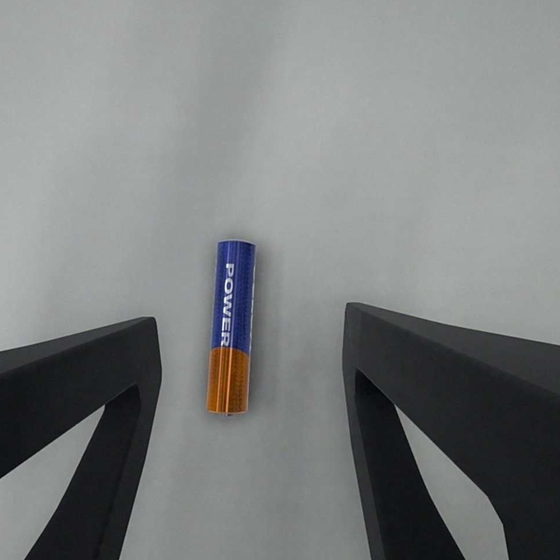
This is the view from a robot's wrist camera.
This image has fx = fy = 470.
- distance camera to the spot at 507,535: 32 millimetres
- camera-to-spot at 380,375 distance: 62 millimetres
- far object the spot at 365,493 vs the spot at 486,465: The spot at 365,493
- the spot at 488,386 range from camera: 34 millimetres
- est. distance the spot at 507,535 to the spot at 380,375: 31 millimetres
